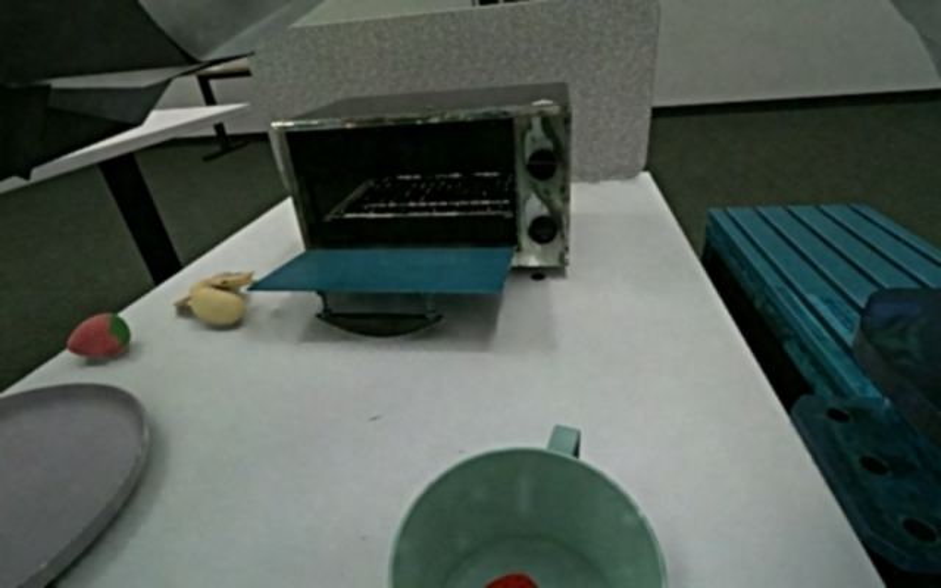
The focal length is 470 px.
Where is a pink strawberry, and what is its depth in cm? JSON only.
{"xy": [109, 332], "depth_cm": 52.5}
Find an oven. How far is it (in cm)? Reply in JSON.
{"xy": [325, 174], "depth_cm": 68.4}
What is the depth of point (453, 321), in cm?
54.7
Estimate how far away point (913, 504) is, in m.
0.295
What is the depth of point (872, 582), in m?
0.270
